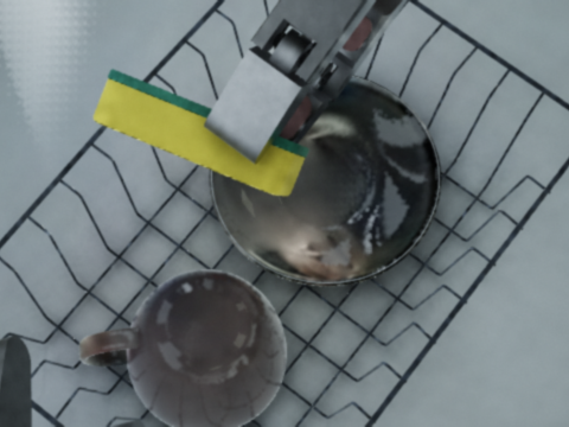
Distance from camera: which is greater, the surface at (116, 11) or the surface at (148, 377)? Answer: surface at (116, 11)
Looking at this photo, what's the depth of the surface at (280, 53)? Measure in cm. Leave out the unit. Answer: 69.6
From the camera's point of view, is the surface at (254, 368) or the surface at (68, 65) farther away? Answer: surface at (68, 65)
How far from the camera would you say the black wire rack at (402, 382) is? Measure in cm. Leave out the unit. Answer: 84.7
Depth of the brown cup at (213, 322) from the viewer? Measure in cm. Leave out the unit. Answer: 86.0
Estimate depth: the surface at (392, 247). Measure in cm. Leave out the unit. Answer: 93.9
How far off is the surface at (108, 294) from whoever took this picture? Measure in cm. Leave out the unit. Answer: 94.9
